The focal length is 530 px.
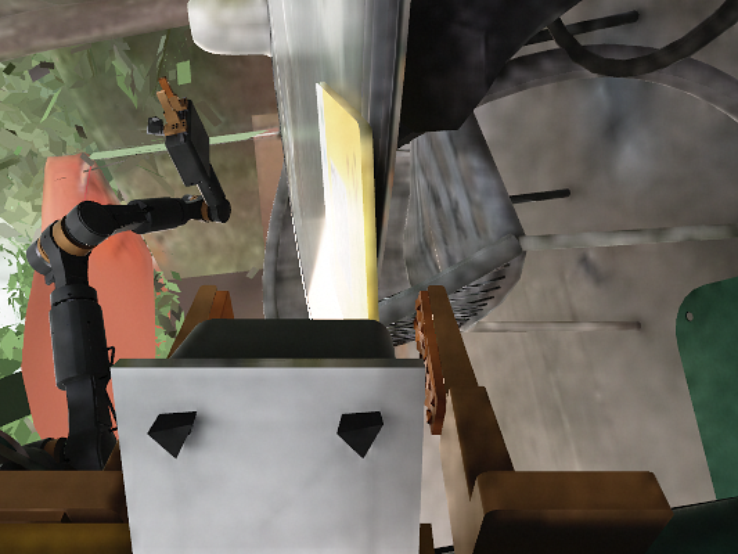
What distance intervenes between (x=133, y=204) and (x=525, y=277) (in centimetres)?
117.9

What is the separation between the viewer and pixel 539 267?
62.08 inches

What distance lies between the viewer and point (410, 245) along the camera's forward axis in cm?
122.2

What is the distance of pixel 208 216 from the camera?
1092mm

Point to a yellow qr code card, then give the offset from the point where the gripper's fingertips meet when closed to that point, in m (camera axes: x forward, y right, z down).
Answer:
(356, 247), offset (0.003, 0.009, -0.016)

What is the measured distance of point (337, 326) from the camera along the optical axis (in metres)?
0.060

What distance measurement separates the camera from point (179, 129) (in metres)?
0.895

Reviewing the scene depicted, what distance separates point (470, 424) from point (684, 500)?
1.243 metres

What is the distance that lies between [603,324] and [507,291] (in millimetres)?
435

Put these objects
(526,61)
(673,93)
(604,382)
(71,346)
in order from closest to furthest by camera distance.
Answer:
1. (526,61)
2. (71,346)
3. (673,93)
4. (604,382)

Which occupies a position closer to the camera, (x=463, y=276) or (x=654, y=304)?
(x=463, y=276)

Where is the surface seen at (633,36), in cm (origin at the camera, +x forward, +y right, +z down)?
(108.0, 52.3, -47.6)

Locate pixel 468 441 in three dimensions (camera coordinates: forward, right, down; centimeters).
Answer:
(9.5, 1.8, 2.9)

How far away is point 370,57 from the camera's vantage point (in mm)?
107

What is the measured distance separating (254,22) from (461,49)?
600mm

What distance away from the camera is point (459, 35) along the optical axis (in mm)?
132

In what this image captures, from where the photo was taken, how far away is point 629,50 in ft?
1.872

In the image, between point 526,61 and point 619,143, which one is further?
point 619,143
